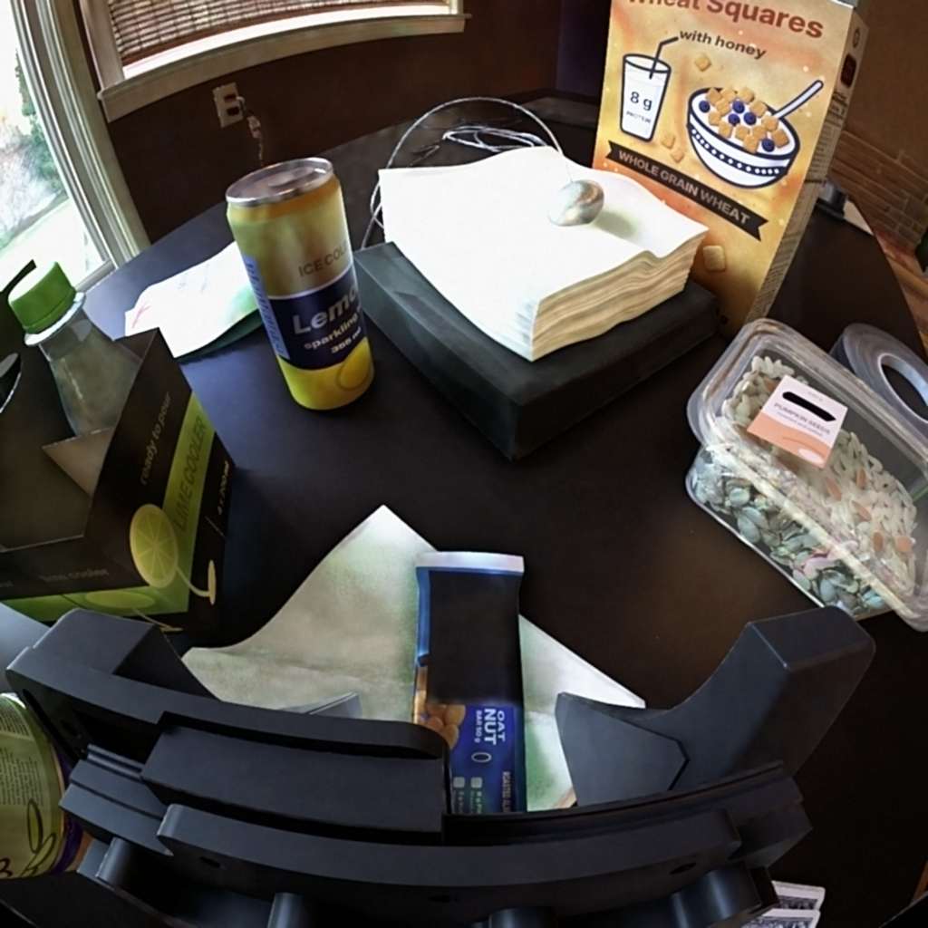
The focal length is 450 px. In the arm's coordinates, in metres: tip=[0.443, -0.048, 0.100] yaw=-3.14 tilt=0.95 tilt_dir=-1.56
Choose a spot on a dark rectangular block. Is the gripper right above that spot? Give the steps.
Dark rectangular block: pixel (550, 387)
Spot straight below the gripper: (458, 707)
Gap right in the picture ~ 0.050 m
Gap up in the picture ~ 0.159 m
Picture right, in the arm's axes = (cos(yaw), sin(yaw)) = (cos(-3.14), sin(-3.14)) = (-1.000, -0.002)
Picture up, in the arm's axes = (-sin(yaw), cos(yaw)) = (0.002, -1.000)
Move = gap right * picture right + gap up * picture up = 0.050 * (-1.000, -0.002) + 0.159 * (0.002, -1.000) = (-0.050, -0.159) m
Goal = tip + move = (0.443, -0.048) + (-0.050, -0.159) = (0.393, -0.207) m
Length of the move = sqrt((-0.050)**2 + (-0.159)**2) = 0.167 m
Lined up (within 0.02 m)? 0.167 >= 0.02, so no
